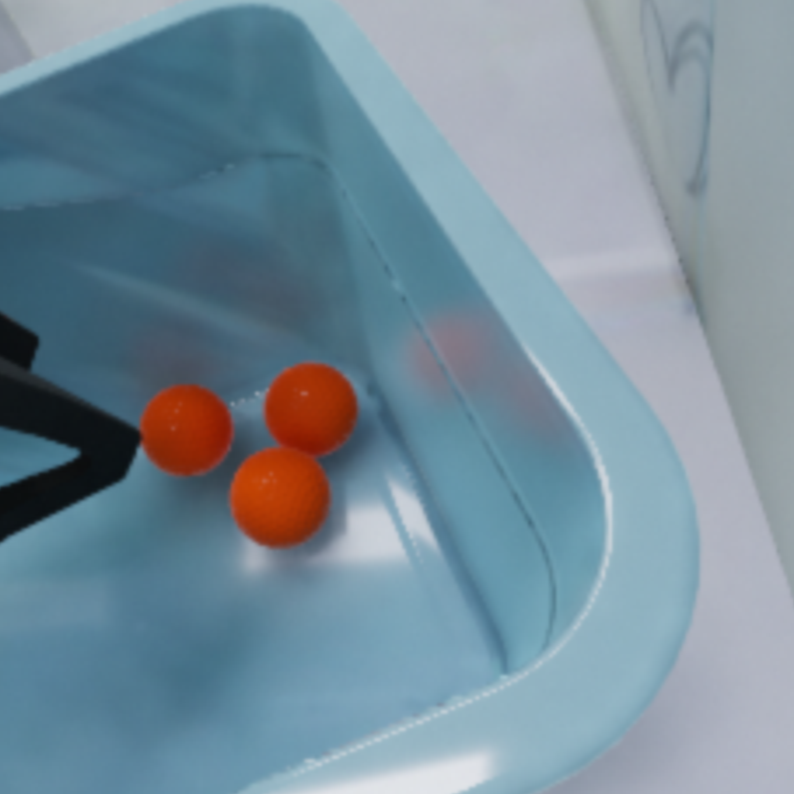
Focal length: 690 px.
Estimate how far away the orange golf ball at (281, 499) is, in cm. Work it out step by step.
Actual span ≈ 4.1 cm
Edge pixels: (281, 447), (281, 549)
Span in pixels = 549 − 447 = 102 px
Depth = focal length × actual span ÷ span in pixels = 690 × 4.1 ÷ 102 = 27.7 cm
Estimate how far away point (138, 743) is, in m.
0.275
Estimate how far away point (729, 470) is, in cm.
28.8
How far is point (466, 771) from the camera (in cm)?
9.2
